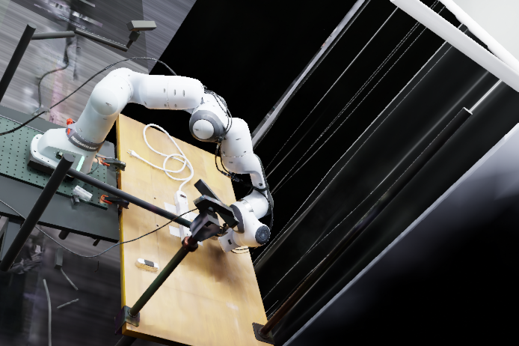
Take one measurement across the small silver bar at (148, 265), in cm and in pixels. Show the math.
True size ≈ 8.7 cm
Edge pixels: (135, 261), (159, 268)
Apparent size = sqrt((159 - 135)^2 + (268 - 261)^2) = 25 px
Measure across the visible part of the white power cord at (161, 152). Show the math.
True size ≈ 26.9 cm
Edge pixels: (144, 140), (193, 175)
Apparent size = sqrt((193 - 144)^2 + (175 - 140)^2) = 60 px
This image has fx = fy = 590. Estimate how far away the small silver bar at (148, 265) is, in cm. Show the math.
Distance from the camera = focal length * true size / apparent size = 590 * 8.7 / 25 = 205.3 cm
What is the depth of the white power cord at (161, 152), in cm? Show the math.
Distance from the camera = focal length * true size / apparent size = 590 * 26.9 / 60 = 264.5 cm
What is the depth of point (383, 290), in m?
1.533
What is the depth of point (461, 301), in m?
1.620
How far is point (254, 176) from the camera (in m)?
2.104
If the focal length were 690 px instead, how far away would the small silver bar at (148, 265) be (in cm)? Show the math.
Distance from the camera = focal length * true size / apparent size = 690 * 8.7 / 25 = 240.1 cm
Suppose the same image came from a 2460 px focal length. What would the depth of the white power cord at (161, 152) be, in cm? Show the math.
Distance from the camera = focal length * true size / apparent size = 2460 * 26.9 / 60 = 1102.9 cm
